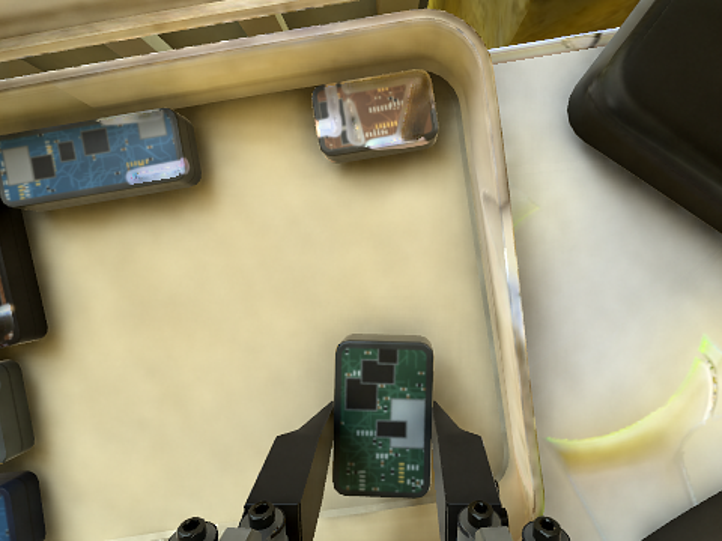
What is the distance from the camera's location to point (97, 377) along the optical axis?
0.197 m

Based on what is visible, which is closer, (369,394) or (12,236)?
(369,394)

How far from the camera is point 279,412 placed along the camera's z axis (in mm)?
189

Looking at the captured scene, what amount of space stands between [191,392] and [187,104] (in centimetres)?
12.1

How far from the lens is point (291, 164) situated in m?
0.185

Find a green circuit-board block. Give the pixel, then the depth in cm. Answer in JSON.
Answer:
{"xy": [387, 374], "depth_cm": 14.5}

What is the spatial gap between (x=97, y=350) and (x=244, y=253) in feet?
0.250

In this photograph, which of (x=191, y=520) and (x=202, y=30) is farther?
(x=202, y=30)

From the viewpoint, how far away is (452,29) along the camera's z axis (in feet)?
0.471

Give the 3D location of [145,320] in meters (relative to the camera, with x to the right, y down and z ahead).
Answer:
(-0.091, 0.022, 0.194)

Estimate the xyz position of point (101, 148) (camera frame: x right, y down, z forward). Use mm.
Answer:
(-99, -47, 177)

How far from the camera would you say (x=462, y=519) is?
89mm

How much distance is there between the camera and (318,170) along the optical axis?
184 millimetres

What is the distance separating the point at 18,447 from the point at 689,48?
0.296m

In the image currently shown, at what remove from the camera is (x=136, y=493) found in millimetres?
197

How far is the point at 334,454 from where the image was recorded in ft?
0.487

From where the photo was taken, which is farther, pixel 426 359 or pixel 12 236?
pixel 12 236

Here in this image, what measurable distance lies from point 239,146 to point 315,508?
0.462 ft
